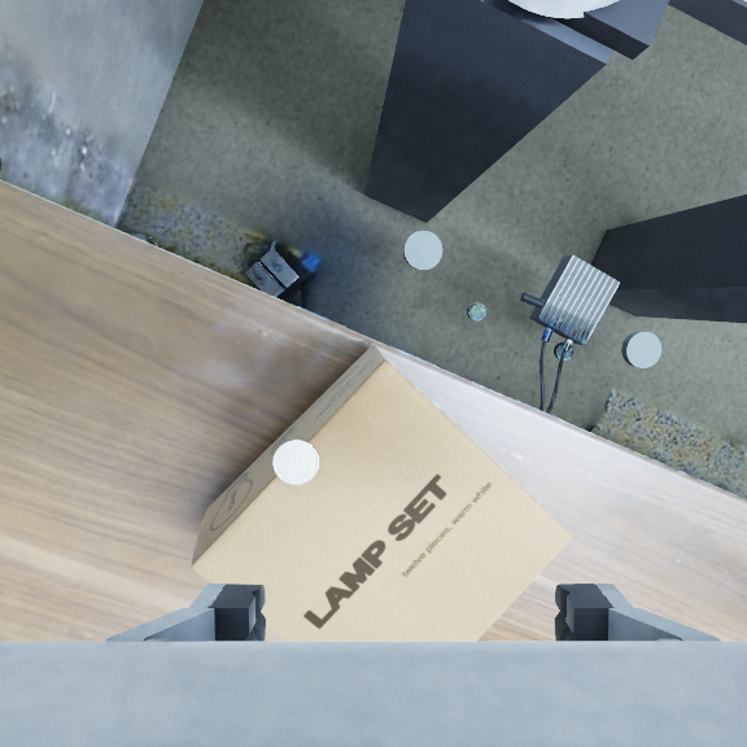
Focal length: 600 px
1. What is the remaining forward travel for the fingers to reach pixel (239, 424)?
242 millimeters
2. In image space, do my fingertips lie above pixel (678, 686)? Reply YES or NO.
YES
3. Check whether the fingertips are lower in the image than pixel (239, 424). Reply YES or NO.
YES
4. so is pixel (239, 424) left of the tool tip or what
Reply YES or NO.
YES
